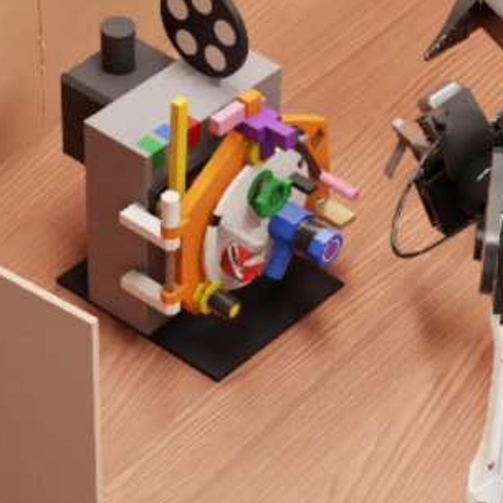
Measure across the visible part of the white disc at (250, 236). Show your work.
Physical size ≈ 14.5 cm
Edges: (224, 284), (298, 152)
Size in the image = sqrt((298 - 224)^2 + (284 - 152)^2) = 151 px
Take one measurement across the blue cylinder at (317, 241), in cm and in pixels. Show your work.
Physical size ≈ 4.7 cm
Edges: (296, 228), (337, 254)
Size in the image = sqrt((337 - 296)^2 + (254 - 228)^2) = 49 px
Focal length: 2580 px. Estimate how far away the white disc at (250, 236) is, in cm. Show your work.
Depth = focal length * physical size / size in the image = 2580 * 14.5 / 151 = 247.7 cm
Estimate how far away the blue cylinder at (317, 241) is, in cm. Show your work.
Depth = focal length * physical size / size in the image = 2580 * 4.7 / 49 = 247.5 cm
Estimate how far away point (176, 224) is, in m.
2.360
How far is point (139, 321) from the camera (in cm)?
250.7
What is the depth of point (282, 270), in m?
2.498
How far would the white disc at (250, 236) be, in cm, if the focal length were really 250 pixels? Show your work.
Depth = focal length * physical size / size in the image = 250 * 14.5 / 151 = 24.0 cm
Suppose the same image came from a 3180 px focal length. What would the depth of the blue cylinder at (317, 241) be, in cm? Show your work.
Depth = focal length * physical size / size in the image = 3180 * 4.7 / 49 = 305.0 cm
